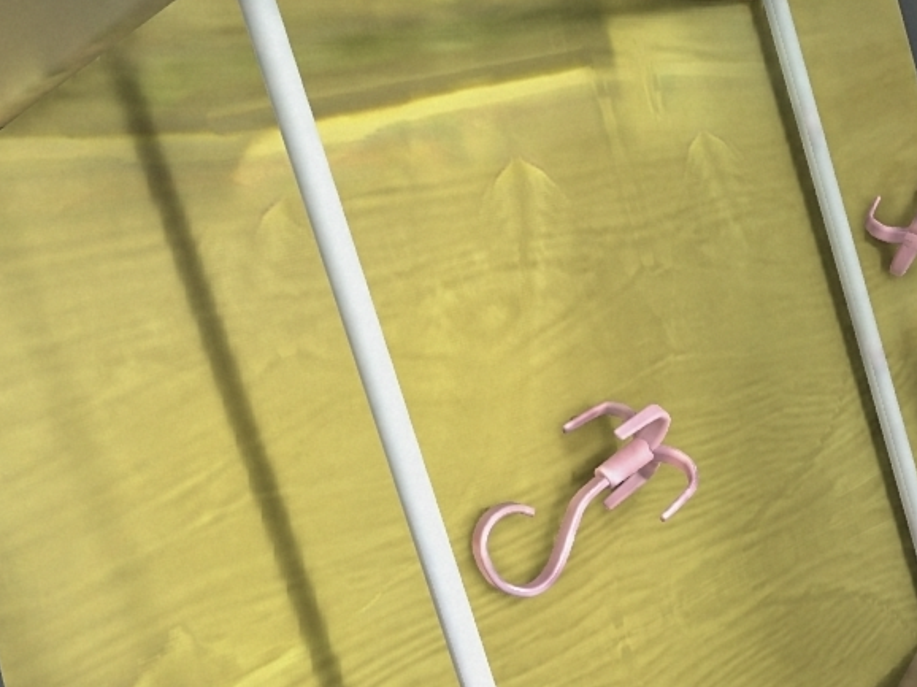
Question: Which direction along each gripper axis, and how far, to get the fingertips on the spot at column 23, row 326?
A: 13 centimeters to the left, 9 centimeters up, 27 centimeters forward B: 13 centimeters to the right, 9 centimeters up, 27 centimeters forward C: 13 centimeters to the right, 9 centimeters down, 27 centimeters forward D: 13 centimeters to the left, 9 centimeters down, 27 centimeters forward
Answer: D: 13 centimeters to the left, 9 centimeters down, 27 centimeters forward

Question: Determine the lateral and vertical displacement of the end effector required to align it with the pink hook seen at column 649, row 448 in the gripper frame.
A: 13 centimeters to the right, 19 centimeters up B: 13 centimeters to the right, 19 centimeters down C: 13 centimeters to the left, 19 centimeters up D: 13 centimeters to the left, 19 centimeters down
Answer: B: 13 centimeters to the right, 19 centimeters down

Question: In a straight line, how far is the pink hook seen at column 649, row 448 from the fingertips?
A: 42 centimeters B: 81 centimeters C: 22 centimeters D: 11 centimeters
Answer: A: 42 centimeters

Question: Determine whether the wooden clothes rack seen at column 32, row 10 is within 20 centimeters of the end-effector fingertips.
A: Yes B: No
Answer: B: No

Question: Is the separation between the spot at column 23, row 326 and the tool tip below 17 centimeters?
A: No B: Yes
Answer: A: No

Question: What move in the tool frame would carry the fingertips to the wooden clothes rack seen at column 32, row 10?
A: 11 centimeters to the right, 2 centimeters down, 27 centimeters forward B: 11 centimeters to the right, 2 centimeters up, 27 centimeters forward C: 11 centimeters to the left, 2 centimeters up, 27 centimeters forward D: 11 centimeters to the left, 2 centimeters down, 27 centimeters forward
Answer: C: 11 centimeters to the left, 2 centimeters up, 27 centimeters forward

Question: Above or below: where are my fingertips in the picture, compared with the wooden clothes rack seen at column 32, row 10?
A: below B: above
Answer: A: below

